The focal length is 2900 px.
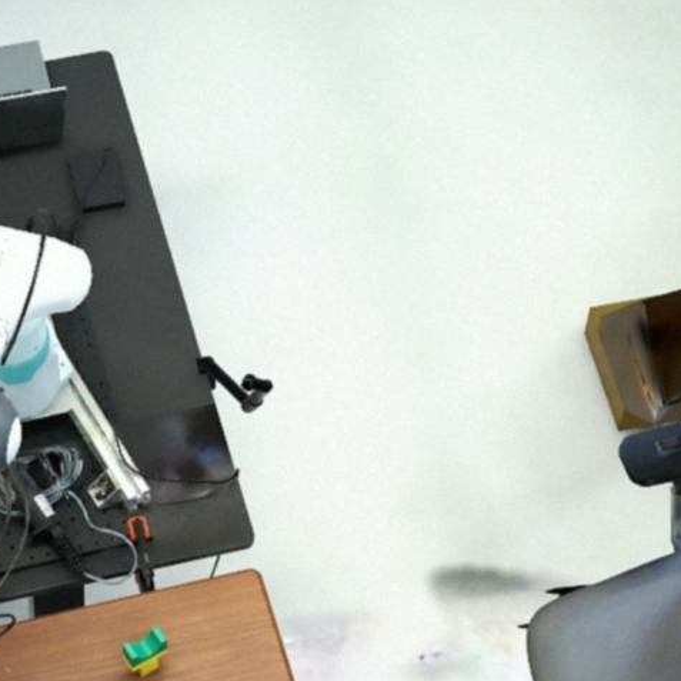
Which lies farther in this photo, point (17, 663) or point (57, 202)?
point (57, 202)

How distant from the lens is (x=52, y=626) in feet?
14.423

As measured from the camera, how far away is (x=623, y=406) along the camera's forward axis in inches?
214.38

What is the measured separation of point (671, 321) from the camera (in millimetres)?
5258

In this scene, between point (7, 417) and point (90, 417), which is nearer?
point (7, 417)

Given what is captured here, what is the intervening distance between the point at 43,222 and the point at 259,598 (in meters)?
0.682

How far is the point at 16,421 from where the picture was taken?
407.1 centimetres

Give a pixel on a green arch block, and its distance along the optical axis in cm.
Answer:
(139, 651), 431.6 cm

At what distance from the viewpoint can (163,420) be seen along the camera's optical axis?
15.232 ft

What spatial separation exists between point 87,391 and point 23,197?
43.0 centimetres

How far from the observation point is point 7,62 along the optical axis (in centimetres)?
499.1

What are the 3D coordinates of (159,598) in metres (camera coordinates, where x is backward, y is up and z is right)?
(-4.431, -0.394, -0.276)

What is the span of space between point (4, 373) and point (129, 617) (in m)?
0.421

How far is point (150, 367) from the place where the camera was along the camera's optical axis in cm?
469.4

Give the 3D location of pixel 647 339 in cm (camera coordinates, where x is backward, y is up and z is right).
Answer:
(-524.2, 0.3, 55.4)

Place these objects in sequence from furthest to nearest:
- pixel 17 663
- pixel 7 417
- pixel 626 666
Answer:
pixel 626 666 → pixel 17 663 → pixel 7 417

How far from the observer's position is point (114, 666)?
14.323 ft

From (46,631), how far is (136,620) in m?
0.137
